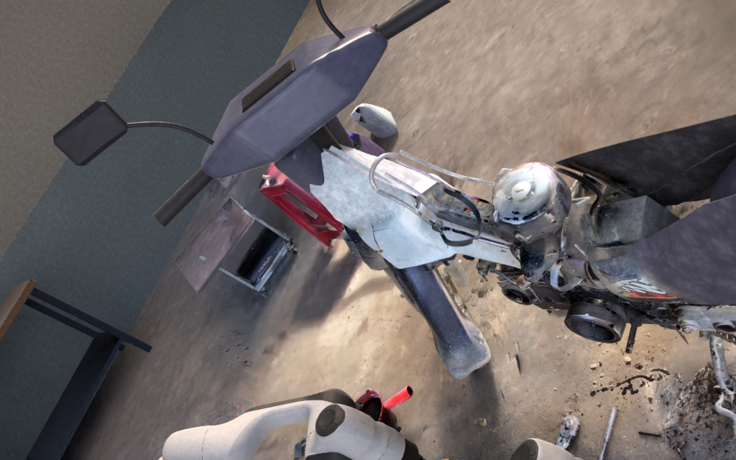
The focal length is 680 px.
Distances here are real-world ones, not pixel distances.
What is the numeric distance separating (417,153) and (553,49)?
69.9 cm

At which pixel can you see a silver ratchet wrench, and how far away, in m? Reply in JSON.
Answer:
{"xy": [569, 430], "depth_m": 1.543}

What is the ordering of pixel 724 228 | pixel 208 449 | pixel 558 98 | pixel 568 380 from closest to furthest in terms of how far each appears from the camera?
pixel 724 228
pixel 208 449
pixel 568 380
pixel 558 98

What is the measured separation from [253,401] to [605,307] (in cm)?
189.7

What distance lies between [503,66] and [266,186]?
1068mm

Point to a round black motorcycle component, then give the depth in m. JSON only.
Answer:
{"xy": [604, 313], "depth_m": 1.250}

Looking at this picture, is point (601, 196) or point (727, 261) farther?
point (601, 196)

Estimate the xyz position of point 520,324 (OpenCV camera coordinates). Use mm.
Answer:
(420, 260, 1874)

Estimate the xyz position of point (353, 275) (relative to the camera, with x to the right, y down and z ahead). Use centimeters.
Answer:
(-5.9, 18.4, 274.4)

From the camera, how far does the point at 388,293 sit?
97.32 inches

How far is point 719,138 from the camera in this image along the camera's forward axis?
0.906 m

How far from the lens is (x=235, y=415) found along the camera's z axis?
2871mm

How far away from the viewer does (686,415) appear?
4.515 ft

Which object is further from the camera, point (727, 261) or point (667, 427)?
point (667, 427)

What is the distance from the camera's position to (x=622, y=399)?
1.507 meters

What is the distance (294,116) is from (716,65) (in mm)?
1276

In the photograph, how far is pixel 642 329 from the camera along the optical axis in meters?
1.565

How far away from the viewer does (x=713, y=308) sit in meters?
1.087

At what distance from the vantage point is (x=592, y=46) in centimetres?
232.6
